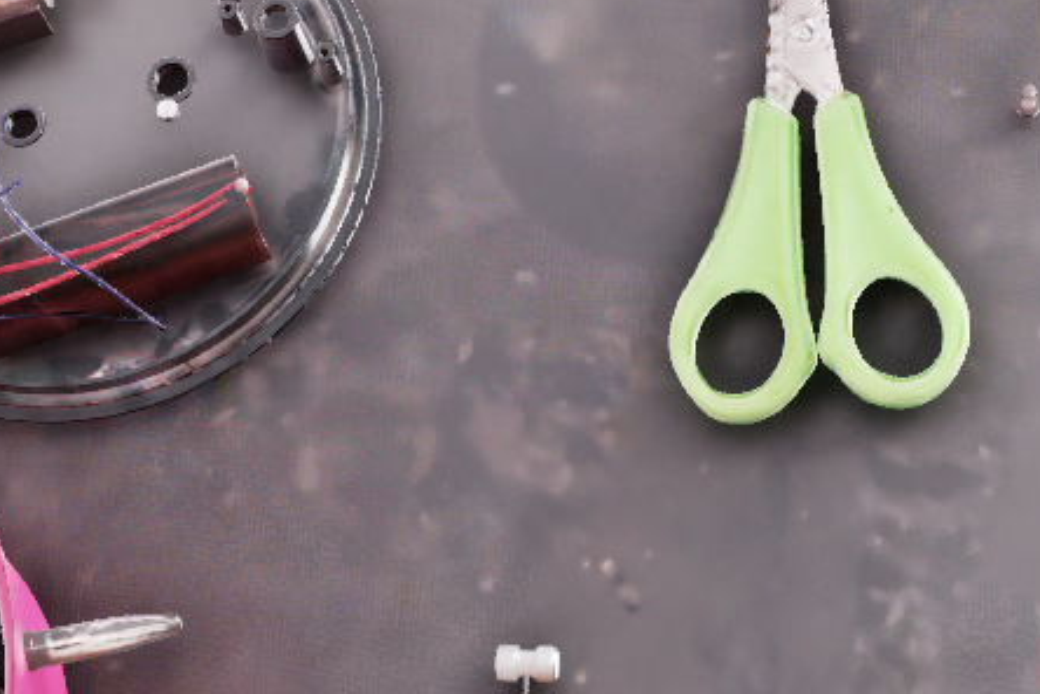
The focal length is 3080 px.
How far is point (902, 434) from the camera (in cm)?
57.7
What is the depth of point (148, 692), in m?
0.566
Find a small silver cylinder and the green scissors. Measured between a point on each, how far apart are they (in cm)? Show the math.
Small silver cylinder: pixel (546, 657), depth: about 55.7 cm
Green scissors: pixel (764, 247), depth: about 58.6 cm
Difference in the image plane: about 8.3 cm
Depth difference = 58.6 - 55.7 = 2.9 cm
Distance = sqrt(difference in the image plane^2 + depth difference^2) = sqrt(8.3^2 + 2.9^2) = 8.8 cm
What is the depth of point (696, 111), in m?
0.606
